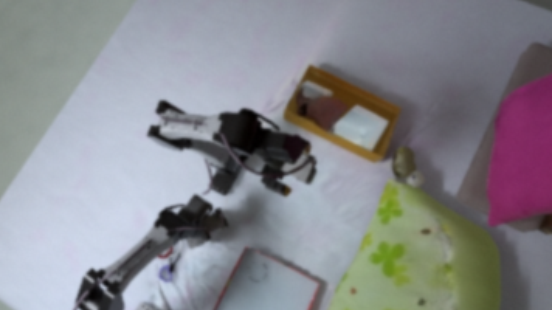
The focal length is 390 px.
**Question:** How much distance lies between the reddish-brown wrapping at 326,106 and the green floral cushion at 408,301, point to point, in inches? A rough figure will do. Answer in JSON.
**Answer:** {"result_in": 26}

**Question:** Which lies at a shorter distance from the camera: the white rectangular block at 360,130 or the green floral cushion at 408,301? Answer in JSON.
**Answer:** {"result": "green floral cushion"}

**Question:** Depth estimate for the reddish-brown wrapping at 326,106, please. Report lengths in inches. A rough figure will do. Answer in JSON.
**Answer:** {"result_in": 51}

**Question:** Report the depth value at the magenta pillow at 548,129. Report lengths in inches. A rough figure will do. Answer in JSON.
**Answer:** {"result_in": 36}

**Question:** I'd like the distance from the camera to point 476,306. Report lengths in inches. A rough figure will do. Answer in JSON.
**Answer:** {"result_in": 40}

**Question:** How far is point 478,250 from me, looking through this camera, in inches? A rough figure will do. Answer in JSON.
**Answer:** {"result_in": 43}

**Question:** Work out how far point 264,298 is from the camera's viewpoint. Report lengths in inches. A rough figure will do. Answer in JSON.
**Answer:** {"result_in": 49}

